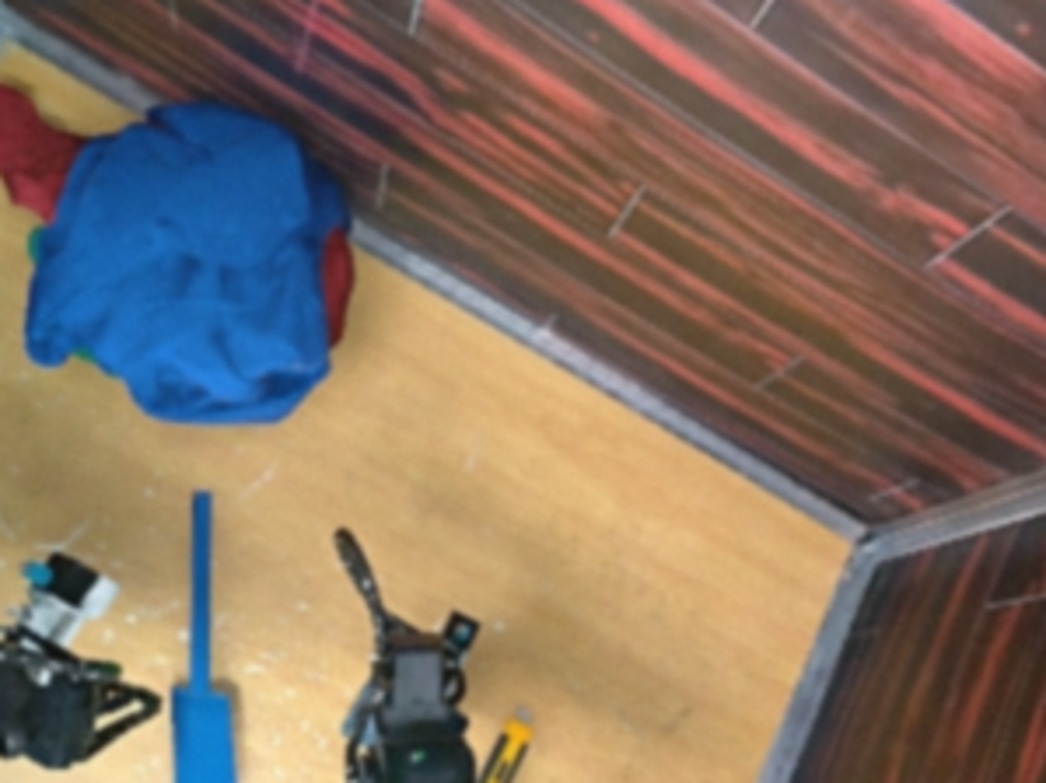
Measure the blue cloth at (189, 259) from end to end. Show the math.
Actual size ~ 33.1 cm
Edges: (165, 422), (213, 101)
Apparent size = sqrt((213 - 165)**2 + (422 - 101)**2) = 325 px
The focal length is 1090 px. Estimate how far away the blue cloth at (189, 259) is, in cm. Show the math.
Depth = focal length * actual size / apparent size = 1090 * 33.1 / 325 = 111.0 cm
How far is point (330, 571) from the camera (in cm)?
115.9
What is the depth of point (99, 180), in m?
1.03
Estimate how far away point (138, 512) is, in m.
1.10
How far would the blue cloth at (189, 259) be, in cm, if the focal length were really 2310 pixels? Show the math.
Depth = focal length * actual size / apparent size = 2310 * 33.1 / 325 = 235.3 cm
